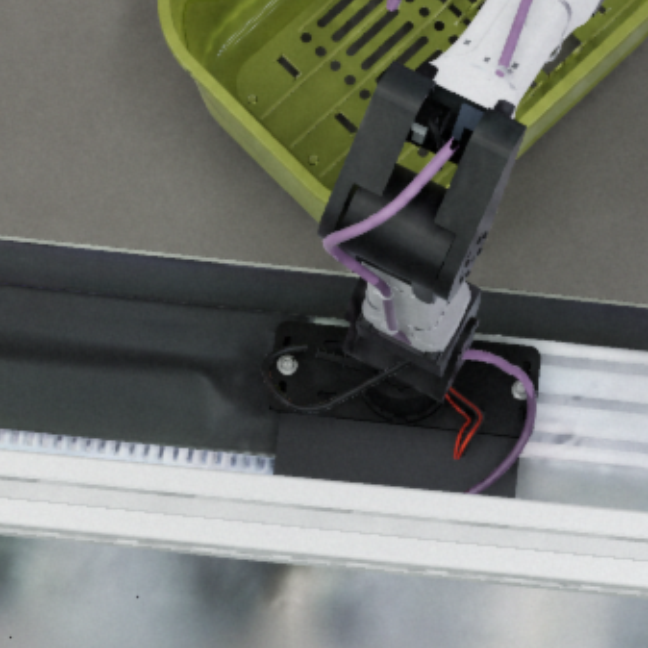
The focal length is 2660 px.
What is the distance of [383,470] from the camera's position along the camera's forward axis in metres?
1.97

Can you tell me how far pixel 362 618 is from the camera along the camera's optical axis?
1965 millimetres

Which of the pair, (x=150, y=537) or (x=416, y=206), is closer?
(x=150, y=537)

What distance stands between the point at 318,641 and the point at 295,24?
48.0 cm

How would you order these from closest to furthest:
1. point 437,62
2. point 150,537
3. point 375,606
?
point 150,537
point 437,62
point 375,606

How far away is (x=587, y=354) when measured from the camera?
78.74 inches

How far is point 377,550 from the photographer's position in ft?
3.39

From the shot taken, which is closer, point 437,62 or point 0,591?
point 437,62

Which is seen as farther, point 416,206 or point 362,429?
point 362,429

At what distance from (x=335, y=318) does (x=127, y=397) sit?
170 mm

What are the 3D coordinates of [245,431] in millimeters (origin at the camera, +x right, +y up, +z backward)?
(-59, -80, -1991)

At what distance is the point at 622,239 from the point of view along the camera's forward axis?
6.653 feet

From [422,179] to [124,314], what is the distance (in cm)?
52.4

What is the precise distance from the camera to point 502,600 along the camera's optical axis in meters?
1.96

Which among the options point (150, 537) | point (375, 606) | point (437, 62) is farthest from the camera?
point (375, 606)

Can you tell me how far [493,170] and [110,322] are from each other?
0.53 metres

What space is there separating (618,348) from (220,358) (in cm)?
30.0

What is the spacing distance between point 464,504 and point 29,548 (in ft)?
3.26

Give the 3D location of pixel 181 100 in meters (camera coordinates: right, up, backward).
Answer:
(-0.111, 0.174, -2.070)

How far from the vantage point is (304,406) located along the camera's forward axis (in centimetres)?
192.8

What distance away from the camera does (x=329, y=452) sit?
6.480 ft

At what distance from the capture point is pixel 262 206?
6.711 feet

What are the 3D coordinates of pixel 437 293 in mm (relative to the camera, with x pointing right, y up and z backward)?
(69, 19, -1614)
